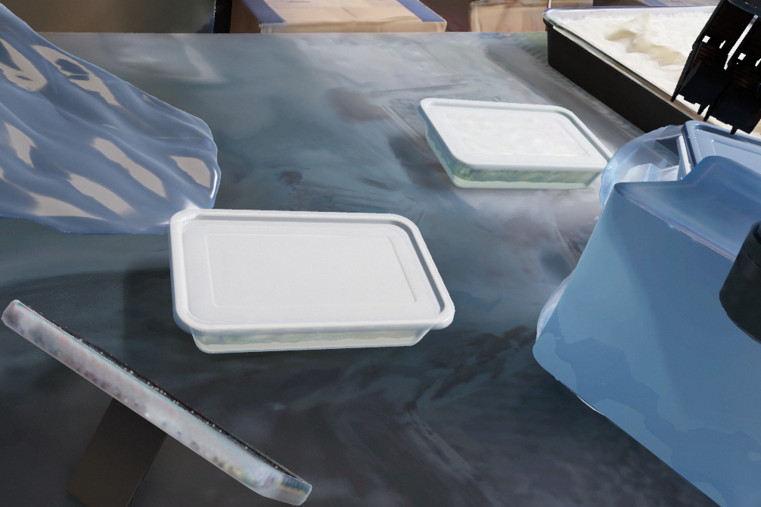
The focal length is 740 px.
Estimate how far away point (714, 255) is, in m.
0.331
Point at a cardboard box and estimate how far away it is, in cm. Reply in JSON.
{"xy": [303, 6], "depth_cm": 79.1}
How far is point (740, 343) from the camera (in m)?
0.340
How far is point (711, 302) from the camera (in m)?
0.341
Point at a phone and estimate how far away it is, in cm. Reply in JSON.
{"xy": [108, 479], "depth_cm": 31.3}
